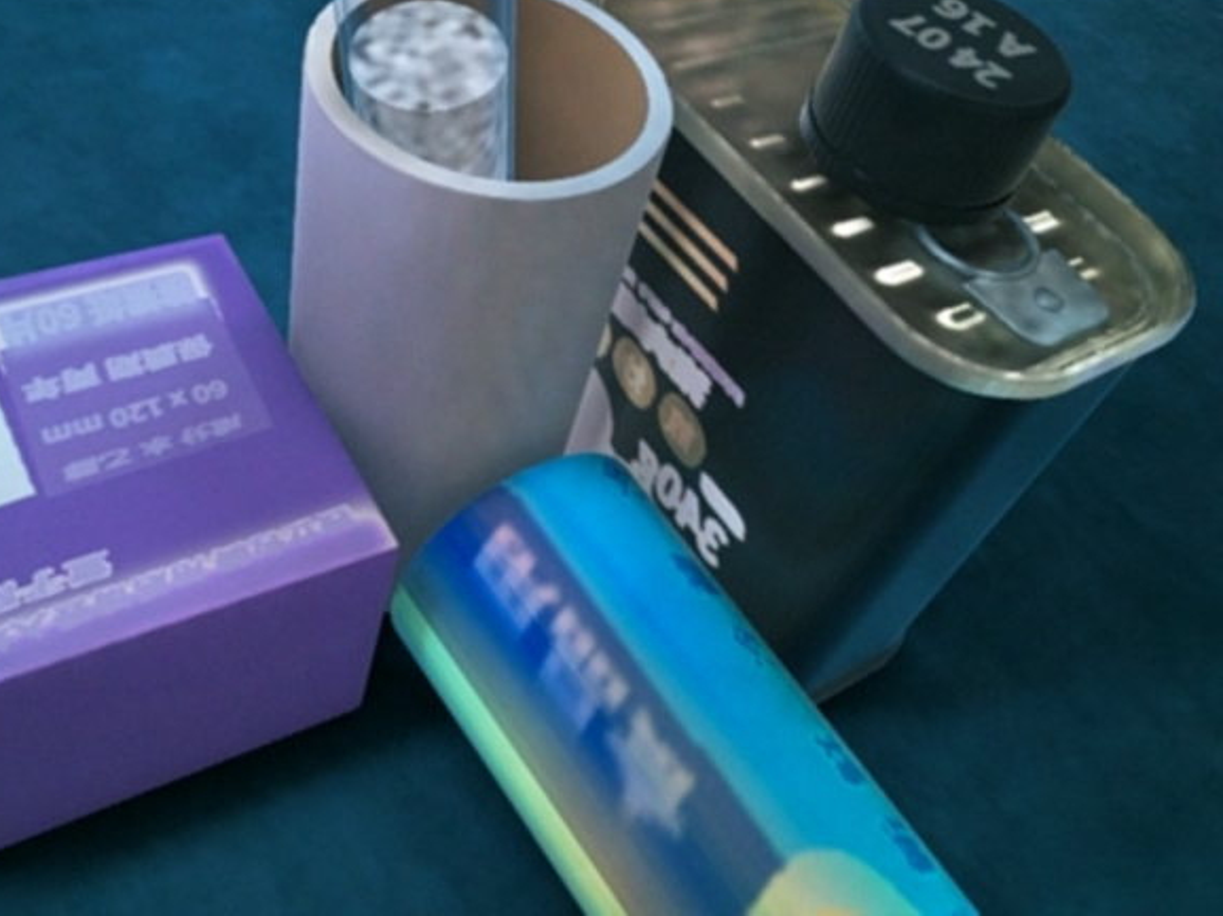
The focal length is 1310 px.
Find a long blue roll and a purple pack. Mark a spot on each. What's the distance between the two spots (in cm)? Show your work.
Long blue roll: pixel (608, 614), depth ≈ 17.8 cm
Purple pack: pixel (43, 436), depth ≈ 17.4 cm
Offset across the image ≈ 7.9 cm
Depth offset = 17.8 - 17.4 = 0.4 cm
Distance = √(offset across the image² + depth offset²) = √(7.9² + 0.4²) = 7.9 cm
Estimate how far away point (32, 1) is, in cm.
30.7
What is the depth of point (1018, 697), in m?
0.239
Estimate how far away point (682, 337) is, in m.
0.194
